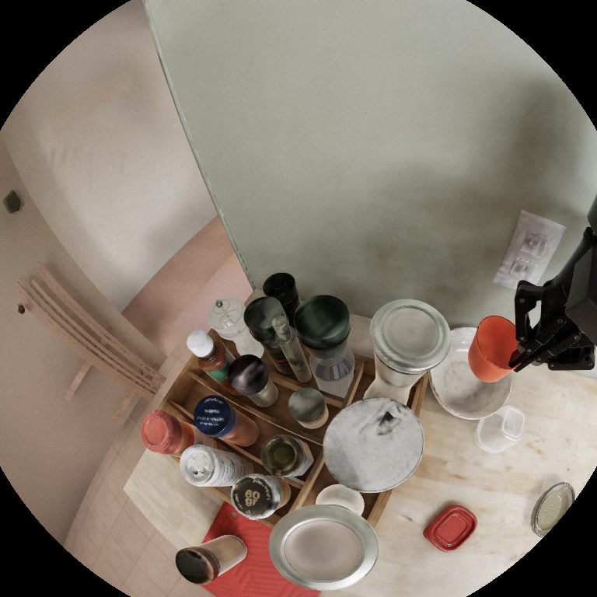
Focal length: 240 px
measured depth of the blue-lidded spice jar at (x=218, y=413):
23.3cm
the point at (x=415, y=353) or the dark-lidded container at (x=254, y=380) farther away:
The dark-lidded container at (x=254, y=380)
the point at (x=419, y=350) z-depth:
15.2cm
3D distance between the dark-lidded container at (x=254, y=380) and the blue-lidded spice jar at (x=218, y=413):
6.1cm
